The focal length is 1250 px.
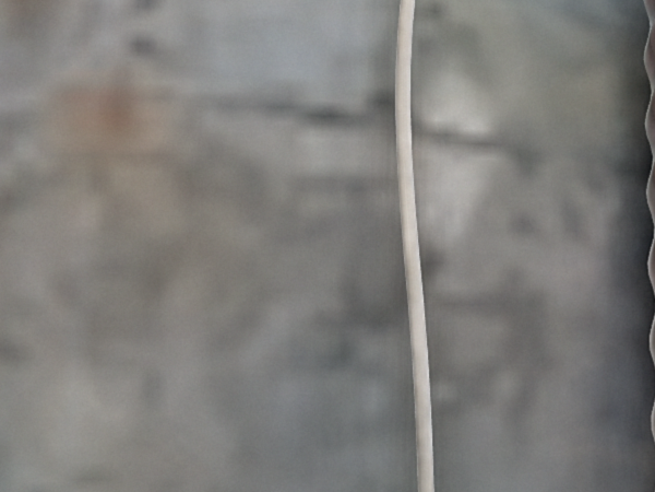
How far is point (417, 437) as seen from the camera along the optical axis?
0.115 m

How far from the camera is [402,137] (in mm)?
120

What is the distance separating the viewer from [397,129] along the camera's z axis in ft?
0.397

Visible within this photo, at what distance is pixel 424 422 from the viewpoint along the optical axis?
0.115 meters
